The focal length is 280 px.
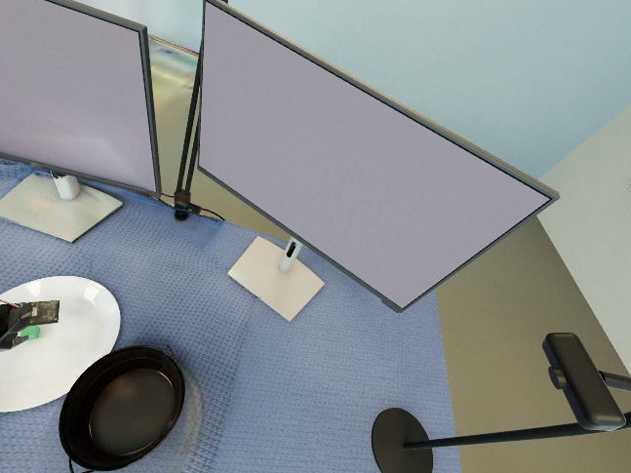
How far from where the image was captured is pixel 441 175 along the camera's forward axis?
14.92 inches

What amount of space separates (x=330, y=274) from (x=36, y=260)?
70.4 cm

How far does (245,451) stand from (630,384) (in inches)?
21.40

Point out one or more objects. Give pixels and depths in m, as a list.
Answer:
- black pot [113, 420]: 0.470 m

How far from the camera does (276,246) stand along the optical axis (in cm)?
81.6

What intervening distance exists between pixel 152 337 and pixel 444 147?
2.076ft

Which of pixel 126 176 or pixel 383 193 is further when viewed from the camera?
pixel 126 176

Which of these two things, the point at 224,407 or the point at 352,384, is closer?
the point at 224,407

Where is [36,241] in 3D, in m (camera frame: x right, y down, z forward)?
(-0.640, 0.010, 0.598)

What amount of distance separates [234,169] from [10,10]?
0.363 meters

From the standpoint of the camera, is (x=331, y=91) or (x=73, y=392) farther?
(x=73, y=392)

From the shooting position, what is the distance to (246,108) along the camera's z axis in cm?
46.1

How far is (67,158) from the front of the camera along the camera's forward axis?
51.2 centimetres

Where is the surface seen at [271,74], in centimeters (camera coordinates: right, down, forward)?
(-6.7, -24.2, 40.6)

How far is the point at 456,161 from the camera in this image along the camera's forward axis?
14.20 inches

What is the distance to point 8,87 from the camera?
0.410 meters

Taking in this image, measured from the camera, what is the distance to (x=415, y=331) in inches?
32.08

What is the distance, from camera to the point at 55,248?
603 mm
